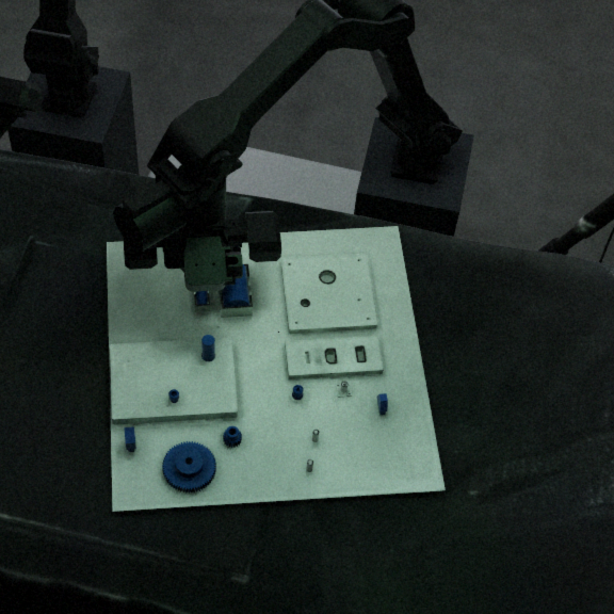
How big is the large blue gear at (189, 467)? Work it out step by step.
Real size ≈ 6.2 cm
Opposite edges: (162, 467), (216, 467)
Size in the image = 216 − 162 = 54 px
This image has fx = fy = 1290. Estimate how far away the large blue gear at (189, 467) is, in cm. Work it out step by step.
Depth = focal length × real size / size in the image = 1290 × 6.2 / 54 = 148.1 cm
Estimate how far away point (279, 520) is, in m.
1.482
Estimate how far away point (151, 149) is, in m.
2.767
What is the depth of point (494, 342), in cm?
161.5
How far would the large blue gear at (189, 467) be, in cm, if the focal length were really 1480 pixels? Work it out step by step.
Depth = focal length × real size / size in the image = 1480 × 6.2 / 54 = 169.9 cm
